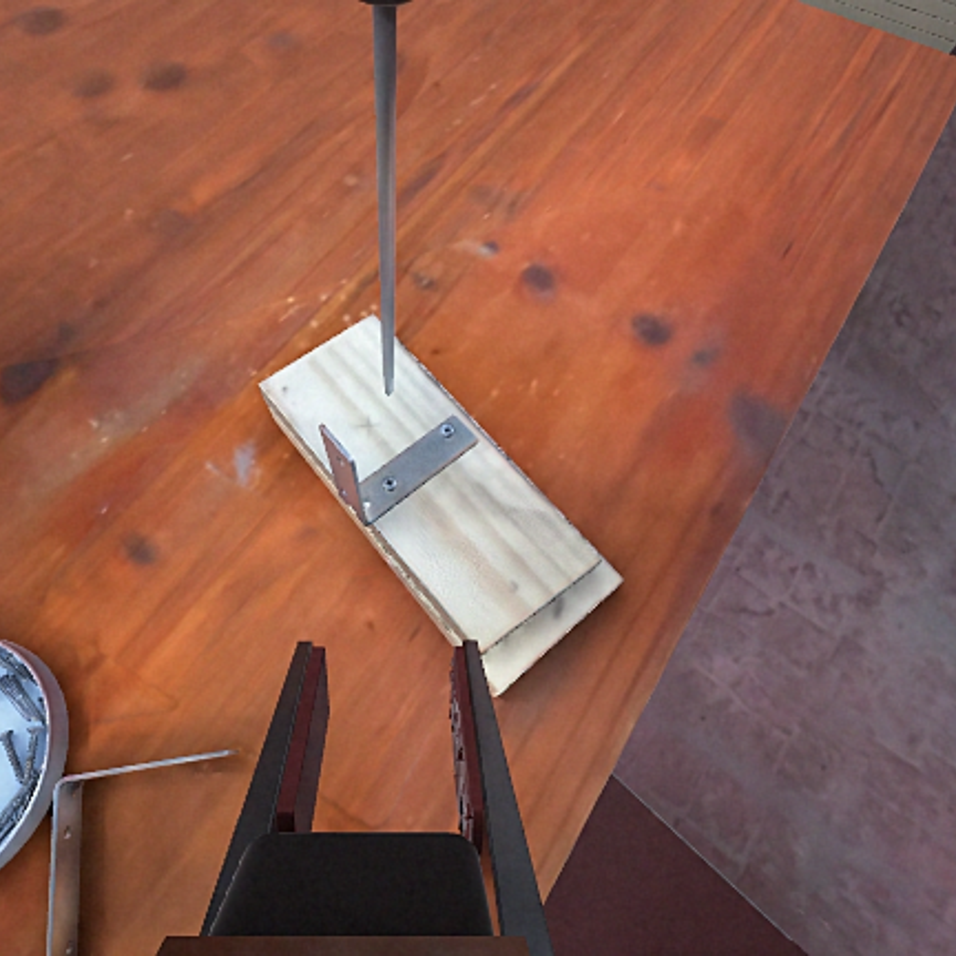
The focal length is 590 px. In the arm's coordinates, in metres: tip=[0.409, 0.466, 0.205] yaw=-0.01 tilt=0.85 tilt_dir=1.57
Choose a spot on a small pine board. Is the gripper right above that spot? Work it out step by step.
Small pine board: at (487, 563)
Where the gripper would land: (395, 704)
Gap right in the image: about 0.036 m
Gap up in the image: about 0.051 m
Image right, in the arm's axes = (cos(yaw), sin(yaw)) = (cos(-0.01), sin(-0.01)) = (1.000, -0.010)
Image up, in the arm's axes = (-sin(yaw), cos(yaw)) = (0.010, 1.000)
Move = gap right * image right + gap up * image up = 0.036 * (1.000, -0.010) + 0.051 * (0.010, 1.000) = (0.037, 0.051) m
New position = tip + move = (0.409, 0.466) + (0.037, 0.051) = (0.446, 0.517) m
Length of the move = sqrt(0.037^2 + 0.051^2) = 0.063 m
Lined up (within 0.02 m)? 0.063 >= 0.02, so no
